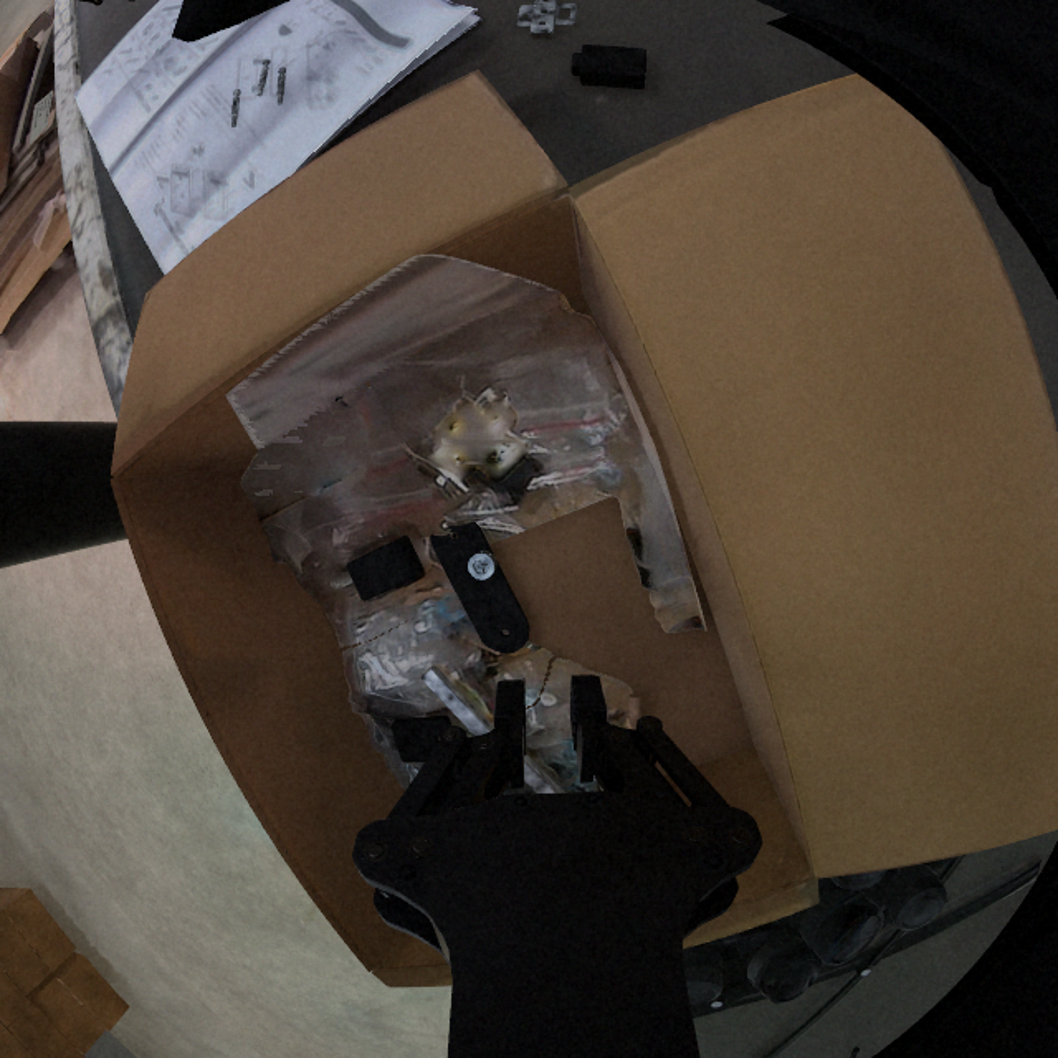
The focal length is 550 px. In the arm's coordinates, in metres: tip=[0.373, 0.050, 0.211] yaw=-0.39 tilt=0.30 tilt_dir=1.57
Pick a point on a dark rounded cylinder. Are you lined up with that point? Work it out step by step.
Dark rounded cylinder: at (837, 915)
Where the gripper would land: (567, 583)
Error right in the image ≈ 0.195 m
Error up in the image ≈ -0.244 m
Image right, in the arm's axes = (cos(yaw), sin(yaw)) = (cos(-0.39), sin(-0.39)) = (0.925, -0.380)
Image up, in the arm's axes = (-sin(yaw), cos(yaw)) = (0.380, 0.925)
Move = error right × image right + error up × image up = 0.195 × (0.925, -0.380) + (-0.244) × (0.380, 0.925) = (0.088, -0.300) m
Goal = tip + move = (0.373, 0.050) + (0.088, -0.300) = (0.461, -0.250) m
Distance to move = √(0.088² + (-0.300)²) = 0.313 m
Lined up (within 0.02 m)? 0.313 ≥ 0.02, so no
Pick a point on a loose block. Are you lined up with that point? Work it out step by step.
Loose block: at (374, 566)
Where the gripper would land: (567, 583)
Error right in the image ≈ -0.105 m
Error up in the image ≈ 0.018 m
Image right, in the arm's axes = (cos(yaw), sin(yaw)) = (cos(-0.39), sin(-0.39)) = (0.925, -0.380)
Image up, in the arm's axes = (-sin(yaw), cos(yaw)) = (0.380, 0.925)
Move = error right × image right + error up × image up = -0.105 × (0.925, -0.380) + 0.018 × (0.380, 0.925) = (-0.090, 0.057) m
Goal = tip + move = (0.373, 0.050) + (-0.090, 0.057) = (0.283, 0.107) m
Distance to move = √((-0.090)² + 0.057²) = 0.107 m
Lined up (within 0.02 m)? 0.107 ≥ 0.02, so no
